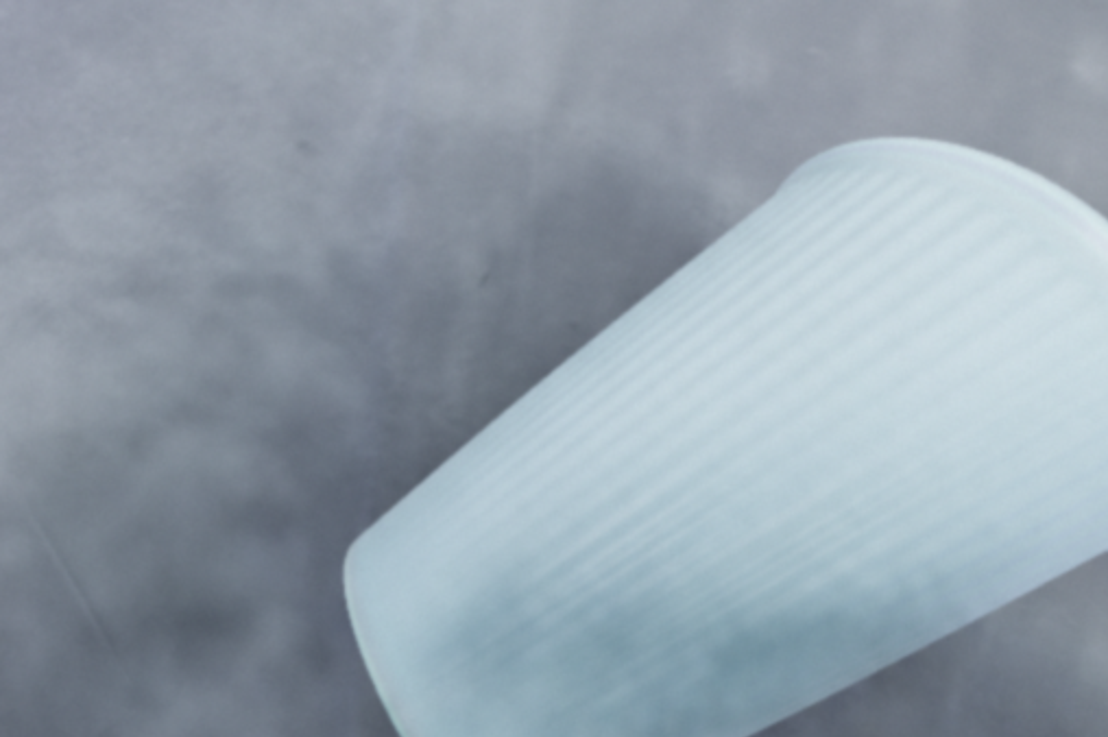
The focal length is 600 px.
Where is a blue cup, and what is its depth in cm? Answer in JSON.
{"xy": [731, 526], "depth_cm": 7.3}
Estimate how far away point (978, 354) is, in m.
0.072
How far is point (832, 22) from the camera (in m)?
0.195
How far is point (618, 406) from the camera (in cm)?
8.3
